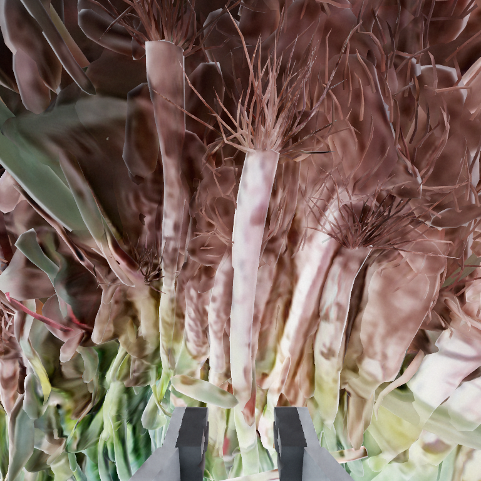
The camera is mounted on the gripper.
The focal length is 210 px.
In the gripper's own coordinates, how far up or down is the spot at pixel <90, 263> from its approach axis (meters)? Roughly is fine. Up: 0.05m.
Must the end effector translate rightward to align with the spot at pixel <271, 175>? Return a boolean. True
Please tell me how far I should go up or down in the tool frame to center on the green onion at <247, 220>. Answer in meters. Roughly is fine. Up: 0.09m.
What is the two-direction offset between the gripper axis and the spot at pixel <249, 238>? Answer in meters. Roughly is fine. Right: 0.01m / up: 0.07m.
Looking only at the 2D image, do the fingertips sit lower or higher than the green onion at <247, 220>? Lower.
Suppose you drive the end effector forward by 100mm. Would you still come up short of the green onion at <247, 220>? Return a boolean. False
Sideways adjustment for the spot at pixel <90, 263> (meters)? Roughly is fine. Left: 0.13m.
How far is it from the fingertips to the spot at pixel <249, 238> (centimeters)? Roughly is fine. Roughly 9cm.
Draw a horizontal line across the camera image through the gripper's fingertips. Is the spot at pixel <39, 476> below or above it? Below.
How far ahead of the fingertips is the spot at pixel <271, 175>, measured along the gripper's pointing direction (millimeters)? Roughly 43mm.
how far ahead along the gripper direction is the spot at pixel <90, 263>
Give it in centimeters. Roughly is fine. Roughly 9cm.
